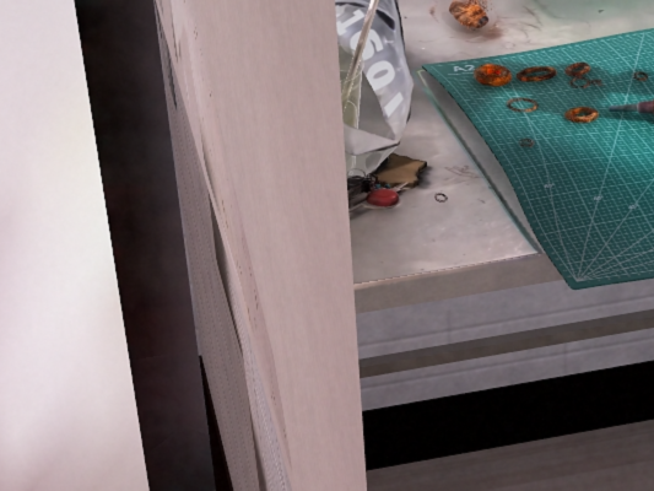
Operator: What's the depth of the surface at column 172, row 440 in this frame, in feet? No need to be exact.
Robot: roughly 8 feet
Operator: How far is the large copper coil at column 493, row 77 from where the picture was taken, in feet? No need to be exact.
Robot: roughly 6 feet
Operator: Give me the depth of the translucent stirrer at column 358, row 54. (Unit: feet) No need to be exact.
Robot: roughly 6 feet
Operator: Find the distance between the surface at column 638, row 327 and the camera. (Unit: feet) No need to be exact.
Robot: roughly 8 feet
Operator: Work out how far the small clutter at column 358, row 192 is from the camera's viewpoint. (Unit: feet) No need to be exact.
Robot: roughly 6 feet
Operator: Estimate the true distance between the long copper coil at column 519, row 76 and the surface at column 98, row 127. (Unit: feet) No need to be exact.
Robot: roughly 2 feet
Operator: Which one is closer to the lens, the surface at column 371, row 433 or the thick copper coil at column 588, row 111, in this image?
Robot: the thick copper coil at column 588, row 111
